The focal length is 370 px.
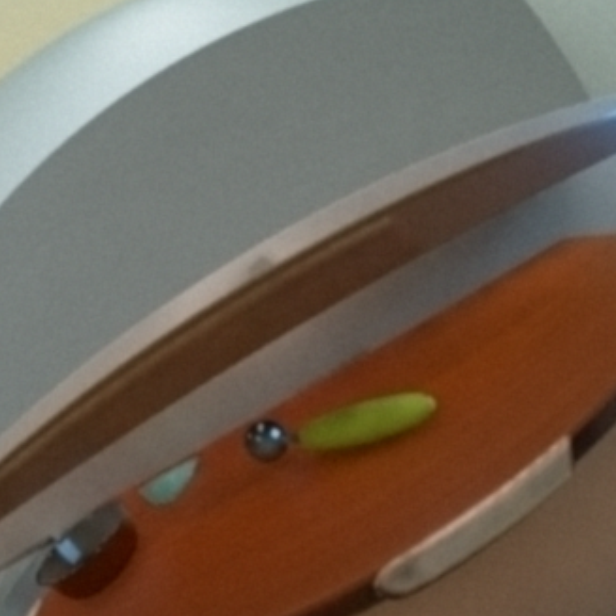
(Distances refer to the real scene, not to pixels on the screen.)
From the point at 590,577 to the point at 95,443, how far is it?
0.48 meters

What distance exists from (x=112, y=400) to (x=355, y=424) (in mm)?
159

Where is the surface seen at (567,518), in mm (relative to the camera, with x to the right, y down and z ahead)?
(227, 167, 225)

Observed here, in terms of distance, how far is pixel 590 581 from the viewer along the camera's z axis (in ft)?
0.80

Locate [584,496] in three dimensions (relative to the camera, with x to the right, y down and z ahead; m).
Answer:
(0.243, 0.148, 0.226)

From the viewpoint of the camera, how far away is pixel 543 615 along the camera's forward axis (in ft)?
0.77

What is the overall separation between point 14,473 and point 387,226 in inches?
9.49

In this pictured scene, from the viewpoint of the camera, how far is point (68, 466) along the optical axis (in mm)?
153

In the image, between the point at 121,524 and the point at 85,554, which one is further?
the point at 85,554

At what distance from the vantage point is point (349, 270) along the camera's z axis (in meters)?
0.17

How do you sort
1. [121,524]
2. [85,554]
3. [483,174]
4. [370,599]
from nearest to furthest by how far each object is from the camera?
[370,599] → [483,174] → [121,524] → [85,554]

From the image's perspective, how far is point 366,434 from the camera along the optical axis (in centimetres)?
24.2

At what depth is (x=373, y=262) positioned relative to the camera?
172 millimetres

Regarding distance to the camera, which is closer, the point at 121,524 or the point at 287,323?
the point at 287,323

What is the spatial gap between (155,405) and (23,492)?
0.352 feet

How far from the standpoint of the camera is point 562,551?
228 mm

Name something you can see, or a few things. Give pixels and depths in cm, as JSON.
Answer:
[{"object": "green tapered rod", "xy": [379, 424], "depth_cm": 23.7}]

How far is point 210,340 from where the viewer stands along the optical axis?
16.3 cm
